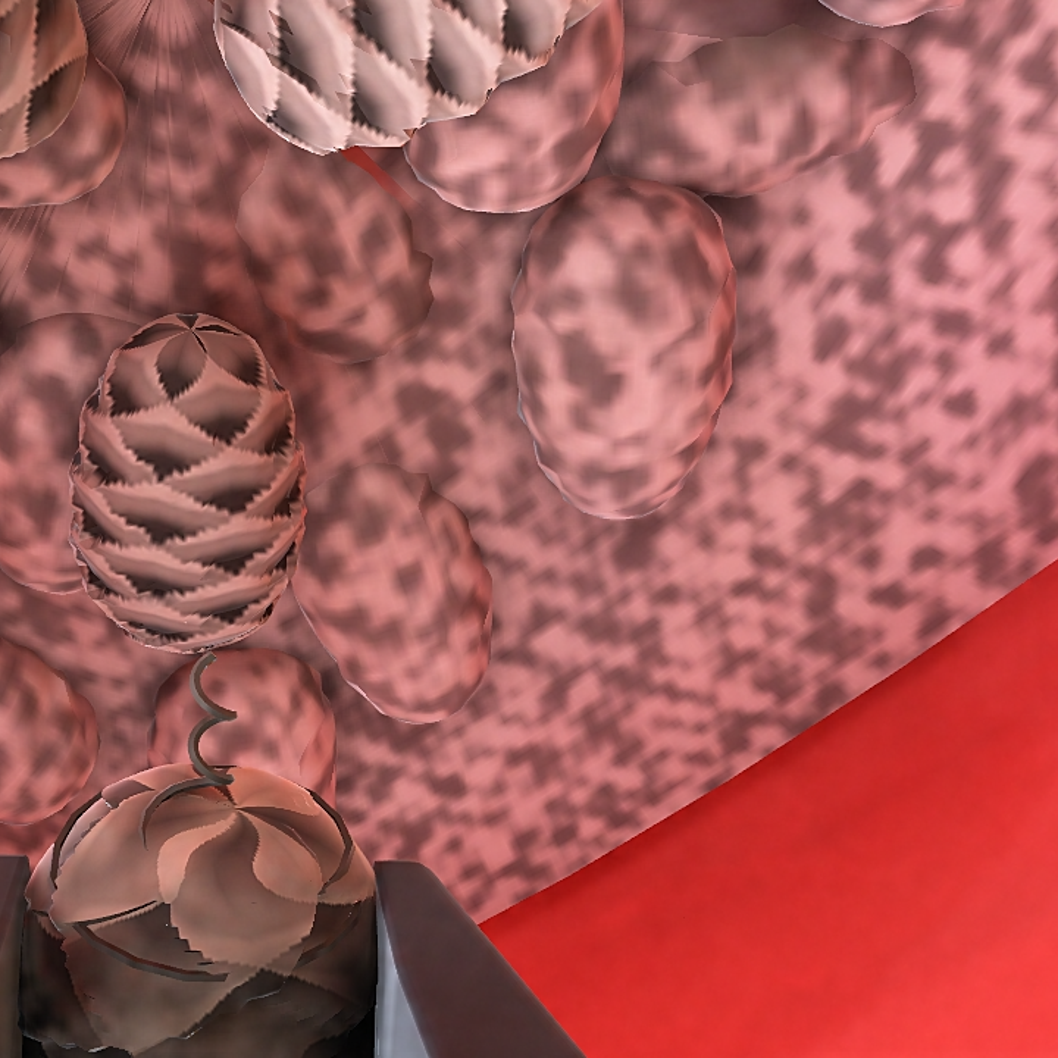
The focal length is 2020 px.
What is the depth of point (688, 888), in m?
0.285
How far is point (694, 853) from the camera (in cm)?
29.2
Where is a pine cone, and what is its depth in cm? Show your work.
Pixel: (174, 453)
Edge pixels: (187, 314), (187, 653)
Span in the image = 653 - 314 = 339 px
Actual span ~ 3.4 cm
Depth = focal length * actual span / span in the image = 2020 * 3.4 / 339 = 20.3 cm
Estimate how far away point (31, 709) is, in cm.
23.4
